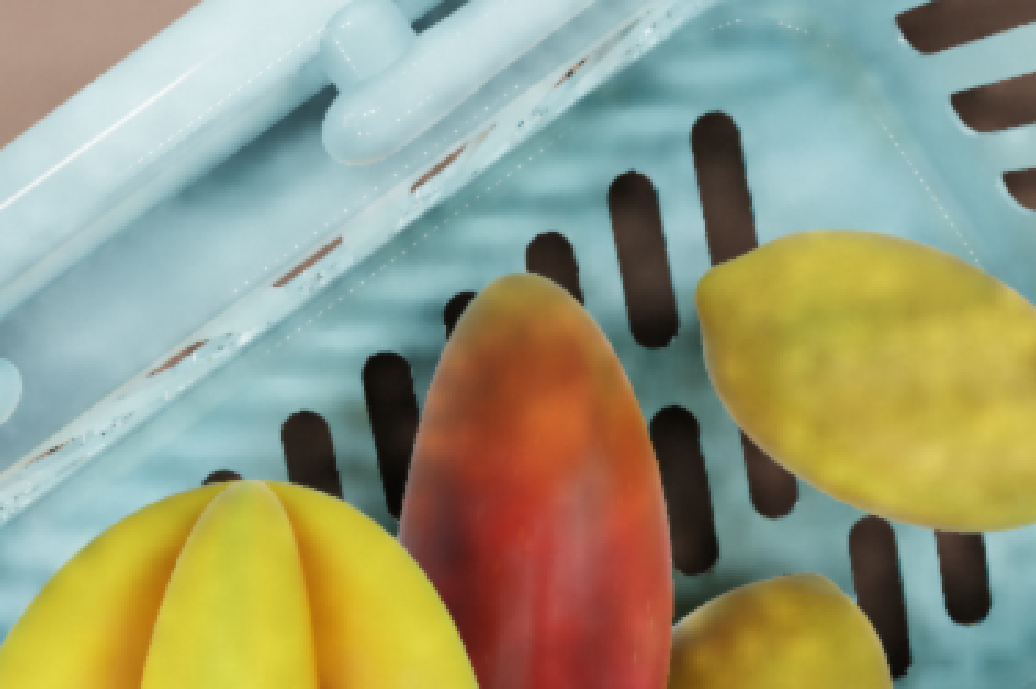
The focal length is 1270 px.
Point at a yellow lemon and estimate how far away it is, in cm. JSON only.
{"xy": [811, 359], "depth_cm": 23.6}
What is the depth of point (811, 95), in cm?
27.6
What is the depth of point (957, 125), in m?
0.256
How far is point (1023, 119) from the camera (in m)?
0.285
